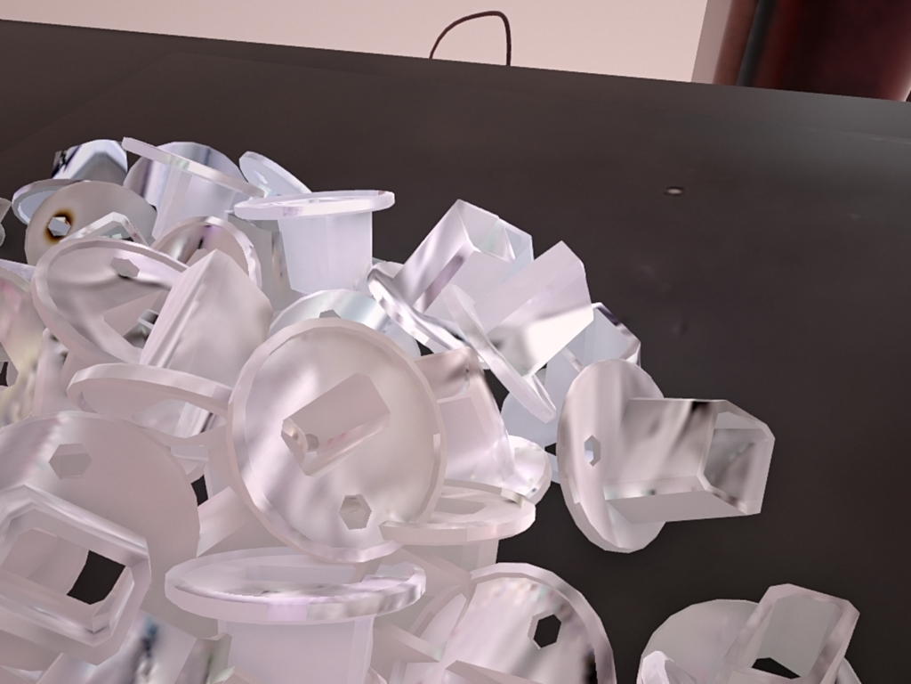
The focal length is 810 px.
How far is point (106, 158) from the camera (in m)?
0.22
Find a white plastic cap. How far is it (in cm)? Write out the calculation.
Location: (518, 326)
Opposite edges: (485, 362), (588, 291)
Size in the image = √((588 - 485)² + (362 - 291)²) = 125 px
True size ≈ 2.4 cm
Distance from the camera = focal length · true size / size in the image = 810 · 2.4 / 125 = 15.6 cm
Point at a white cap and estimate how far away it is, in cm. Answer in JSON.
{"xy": [342, 231], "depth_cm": 16.7}
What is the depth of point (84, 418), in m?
0.11
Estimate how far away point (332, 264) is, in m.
0.17
